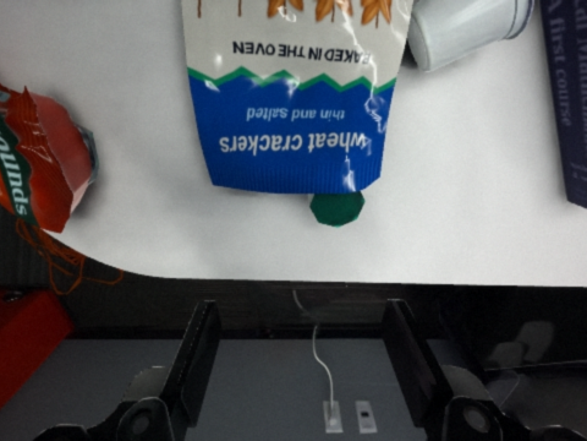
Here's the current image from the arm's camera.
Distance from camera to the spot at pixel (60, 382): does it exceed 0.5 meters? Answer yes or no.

yes

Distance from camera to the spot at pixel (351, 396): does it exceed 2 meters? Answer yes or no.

no

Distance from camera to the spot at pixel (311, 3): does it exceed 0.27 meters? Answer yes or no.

no

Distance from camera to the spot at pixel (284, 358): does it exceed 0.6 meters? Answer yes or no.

yes

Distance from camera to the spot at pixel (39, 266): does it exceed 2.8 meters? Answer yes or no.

no

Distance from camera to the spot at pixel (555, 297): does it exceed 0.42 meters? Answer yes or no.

yes

